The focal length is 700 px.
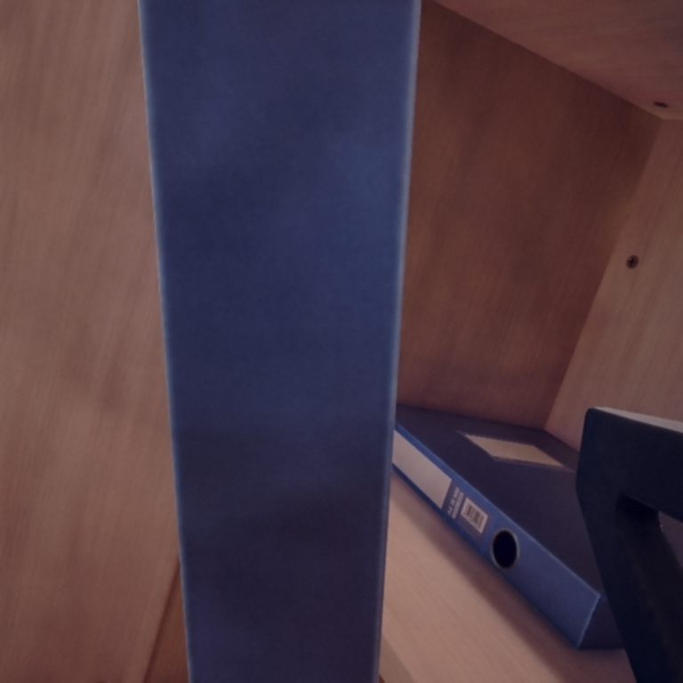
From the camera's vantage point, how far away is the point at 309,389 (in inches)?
4.09

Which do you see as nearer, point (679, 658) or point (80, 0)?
point (679, 658)

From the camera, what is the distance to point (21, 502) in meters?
0.606

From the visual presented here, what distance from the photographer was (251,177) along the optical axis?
0.092 metres

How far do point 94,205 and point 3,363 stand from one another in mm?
151

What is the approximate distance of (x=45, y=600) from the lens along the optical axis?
63.1 centimetres

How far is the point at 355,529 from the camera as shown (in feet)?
0.372

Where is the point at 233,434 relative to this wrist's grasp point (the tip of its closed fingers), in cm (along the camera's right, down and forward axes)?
(-0.8, -0.2, 0.1)

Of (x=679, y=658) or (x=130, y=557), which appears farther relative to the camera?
(x=130, y=557)

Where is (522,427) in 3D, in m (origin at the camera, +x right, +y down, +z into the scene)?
(0.196, 0.093, 0.758)

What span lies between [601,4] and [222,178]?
0.489 m

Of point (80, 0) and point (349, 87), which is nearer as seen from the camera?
point (349, 87)

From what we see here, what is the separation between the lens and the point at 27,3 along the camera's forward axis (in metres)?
0.519

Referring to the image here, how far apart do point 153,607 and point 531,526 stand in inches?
14.56

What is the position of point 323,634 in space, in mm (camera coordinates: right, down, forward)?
(-3, 51, 122)

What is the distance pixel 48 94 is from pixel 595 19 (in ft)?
1.361

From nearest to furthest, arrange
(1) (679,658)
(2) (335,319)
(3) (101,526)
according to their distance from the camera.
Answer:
1. (1) (679,658)
2. (2) (335,319)
3. (3) (101,526)

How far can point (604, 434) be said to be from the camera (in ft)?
0.313

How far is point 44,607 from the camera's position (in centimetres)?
63.2

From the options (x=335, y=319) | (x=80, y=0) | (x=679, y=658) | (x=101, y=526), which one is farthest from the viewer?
(x=101, y=526)

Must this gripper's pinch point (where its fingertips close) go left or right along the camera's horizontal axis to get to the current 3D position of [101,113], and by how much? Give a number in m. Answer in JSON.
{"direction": "left", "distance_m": 0.178}

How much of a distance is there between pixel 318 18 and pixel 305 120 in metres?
0.012

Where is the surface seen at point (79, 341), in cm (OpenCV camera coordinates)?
(-21.8, 0.0, 58.3)

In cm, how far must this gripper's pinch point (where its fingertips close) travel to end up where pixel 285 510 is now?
1.3

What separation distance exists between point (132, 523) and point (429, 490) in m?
0.270

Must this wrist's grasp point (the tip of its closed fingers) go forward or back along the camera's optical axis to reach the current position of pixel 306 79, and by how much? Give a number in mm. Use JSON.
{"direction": "back", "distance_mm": 18}

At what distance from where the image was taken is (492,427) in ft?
2.346
